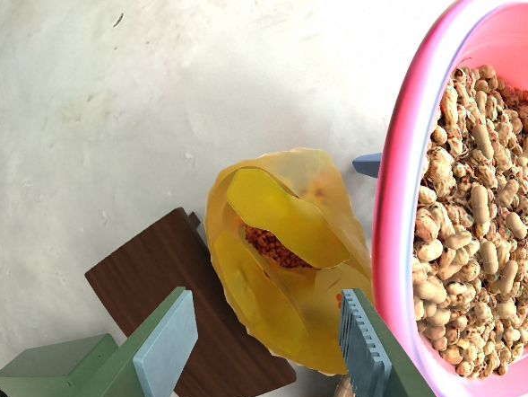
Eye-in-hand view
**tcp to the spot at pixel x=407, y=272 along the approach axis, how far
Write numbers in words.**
Four centimetres.

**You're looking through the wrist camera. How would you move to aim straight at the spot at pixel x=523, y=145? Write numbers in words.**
Right by twenty-nine centimetres; up by ten centimetres.

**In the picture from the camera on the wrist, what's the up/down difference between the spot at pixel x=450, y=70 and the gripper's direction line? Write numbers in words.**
Up by twelve centimetres.

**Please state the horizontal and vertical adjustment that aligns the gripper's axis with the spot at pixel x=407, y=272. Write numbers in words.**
Right by seven centimetres; up by zero centimetres.

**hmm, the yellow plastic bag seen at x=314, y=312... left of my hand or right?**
Right.

